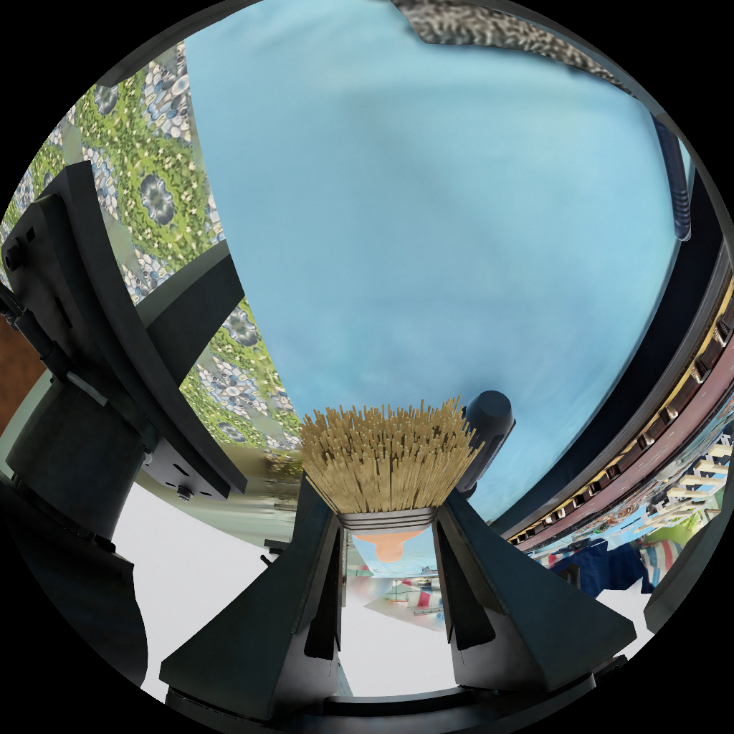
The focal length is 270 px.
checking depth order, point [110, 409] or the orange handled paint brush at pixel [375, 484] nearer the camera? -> The orange handled paint brush at pixel [375, 484]
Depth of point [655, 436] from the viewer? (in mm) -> About 129 millimetres
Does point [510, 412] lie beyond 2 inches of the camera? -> Yes
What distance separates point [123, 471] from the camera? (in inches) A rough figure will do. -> About 3 inches
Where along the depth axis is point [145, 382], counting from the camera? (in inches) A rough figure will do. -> About 4 inches
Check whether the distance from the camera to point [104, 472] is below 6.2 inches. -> Yes
